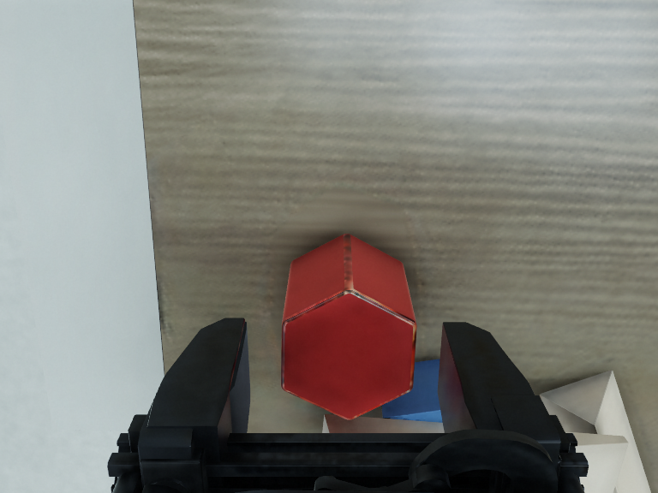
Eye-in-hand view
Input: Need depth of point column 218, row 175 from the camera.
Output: About 21 centimeters
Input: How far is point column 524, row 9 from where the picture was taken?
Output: About 19 centimeters
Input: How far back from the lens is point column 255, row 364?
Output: About 23 centimeters
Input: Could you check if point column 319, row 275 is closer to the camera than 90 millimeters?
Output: Nope
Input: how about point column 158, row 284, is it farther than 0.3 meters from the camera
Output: Nope
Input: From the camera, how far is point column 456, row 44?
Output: About 19 centimeters
